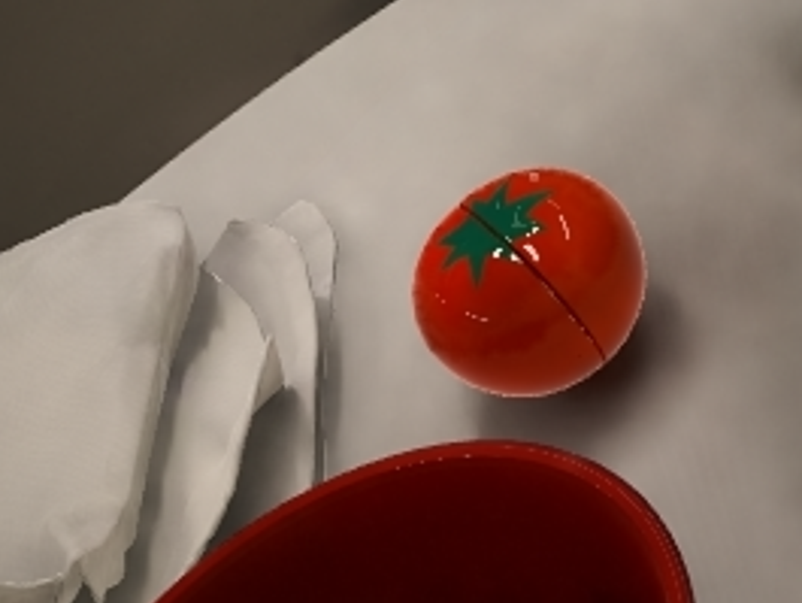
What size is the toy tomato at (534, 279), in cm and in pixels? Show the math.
Actual size: about 5.9 cm
Edge pixels: (445, 369), (617, 197)
Size in the image = sqrt((617 - 445)^2 + (369 - 197)^2) = 243 px
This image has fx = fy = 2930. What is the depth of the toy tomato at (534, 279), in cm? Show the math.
Distance = focal length * actual size / size in the image = 2930 * 5.9 / 243 = 71.1 cm
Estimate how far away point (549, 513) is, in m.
0.62
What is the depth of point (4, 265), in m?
0.82
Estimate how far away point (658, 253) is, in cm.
74.3
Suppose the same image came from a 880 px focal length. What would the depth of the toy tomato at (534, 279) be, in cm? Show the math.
Distance = focal length * actual size / size in the image = 880 * 5.9 / 243 = 21.4 cm
